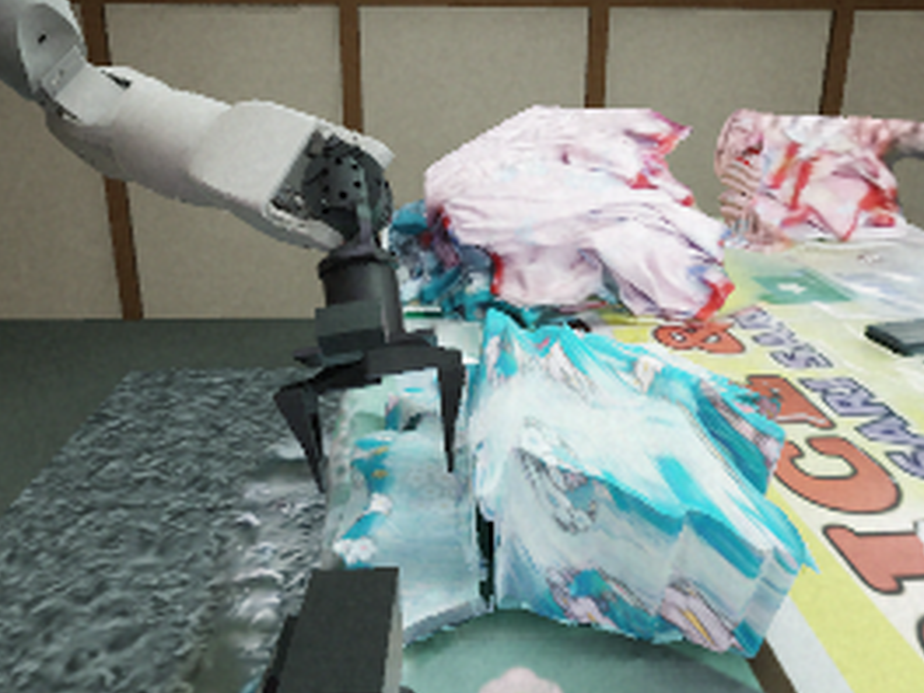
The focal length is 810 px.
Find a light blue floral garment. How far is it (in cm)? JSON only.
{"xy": [418, 477], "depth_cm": 63.3}
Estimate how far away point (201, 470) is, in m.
2.175
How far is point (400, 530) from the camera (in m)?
0.569
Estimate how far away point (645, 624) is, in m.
0.494
